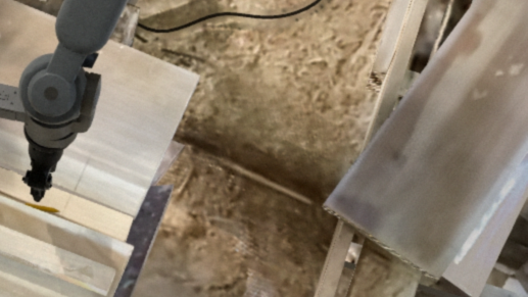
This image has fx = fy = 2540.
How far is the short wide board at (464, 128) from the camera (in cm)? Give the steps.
Physical span: about 22.4 cm
Edges: (408, 89), (518, 166)
Apparent span = sqrt((518 - 408)^2 + (166 - 89)^2) = 134 px
Distance = focal length * physical span / apparent span = 2540 * 22.4 / 134 = 424.6 cm
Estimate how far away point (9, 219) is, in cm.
366.8
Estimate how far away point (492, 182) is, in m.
4.191
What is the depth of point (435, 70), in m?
4.258
